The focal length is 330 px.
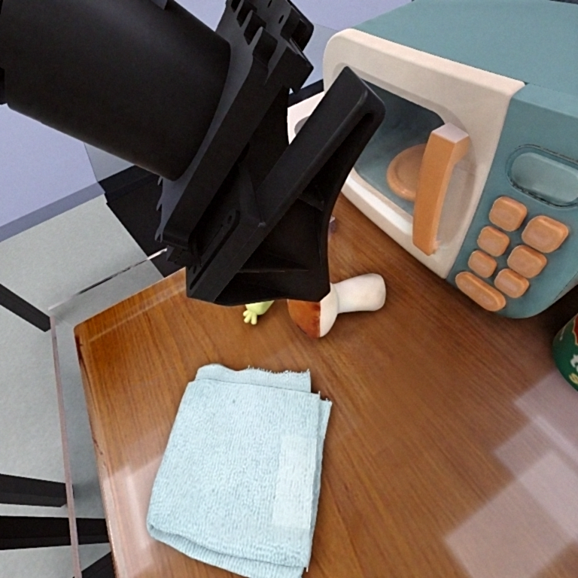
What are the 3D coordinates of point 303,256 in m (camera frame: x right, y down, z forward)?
(0.007, -0.016, 0.159)

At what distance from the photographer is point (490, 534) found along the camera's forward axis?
0.178 meters

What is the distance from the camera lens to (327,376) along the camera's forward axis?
0.245 meters

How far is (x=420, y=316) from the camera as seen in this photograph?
0.261 metres

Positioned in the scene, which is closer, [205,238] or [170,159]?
[170,159]

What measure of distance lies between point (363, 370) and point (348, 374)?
0.036 feet

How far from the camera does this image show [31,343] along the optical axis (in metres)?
1.212

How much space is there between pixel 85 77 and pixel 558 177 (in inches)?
7.67

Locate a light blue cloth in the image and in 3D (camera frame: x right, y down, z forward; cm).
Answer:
(255, 491), at (-2.1, 12.4, 19.9)

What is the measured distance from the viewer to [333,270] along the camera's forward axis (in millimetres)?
303

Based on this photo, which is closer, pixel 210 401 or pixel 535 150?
pixel 535 150

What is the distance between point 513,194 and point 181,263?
17.9 centimetres

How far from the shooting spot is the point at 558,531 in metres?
0.174

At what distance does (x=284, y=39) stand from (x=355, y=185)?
0.787 feet

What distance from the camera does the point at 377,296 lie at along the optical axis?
0.260 meters

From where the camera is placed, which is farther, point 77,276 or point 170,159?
point 77,276

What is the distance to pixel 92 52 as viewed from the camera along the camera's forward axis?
9.1 cm

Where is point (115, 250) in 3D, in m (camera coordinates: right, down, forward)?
(-0.766, -0.168, 1.439)
